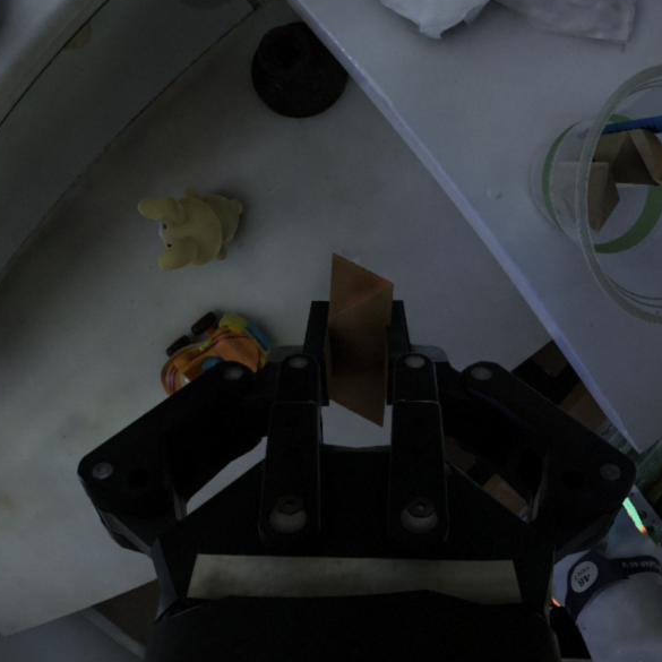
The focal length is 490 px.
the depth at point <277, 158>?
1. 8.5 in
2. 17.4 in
2.

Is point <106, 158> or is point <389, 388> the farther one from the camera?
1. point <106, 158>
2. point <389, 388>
1.

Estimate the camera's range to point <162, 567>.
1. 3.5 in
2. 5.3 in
1.

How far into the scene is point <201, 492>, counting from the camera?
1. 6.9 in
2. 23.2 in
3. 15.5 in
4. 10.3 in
2.

